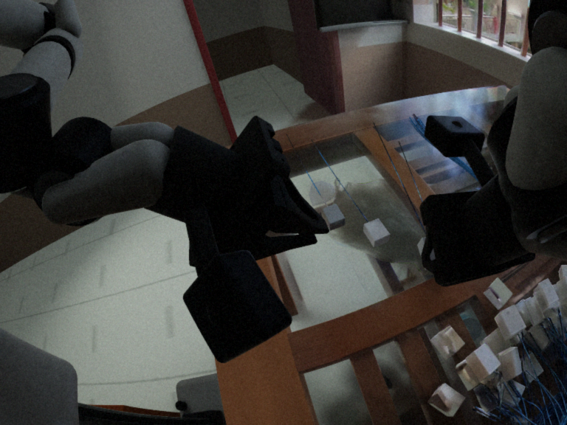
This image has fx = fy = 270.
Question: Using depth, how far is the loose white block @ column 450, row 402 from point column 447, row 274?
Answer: about 167 mm

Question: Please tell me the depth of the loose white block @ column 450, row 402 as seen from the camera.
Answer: about 183 mm

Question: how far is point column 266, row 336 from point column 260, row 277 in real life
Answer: about 28 mm

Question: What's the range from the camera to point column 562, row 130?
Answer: about 36 mm

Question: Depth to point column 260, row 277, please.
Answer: about 115 mm

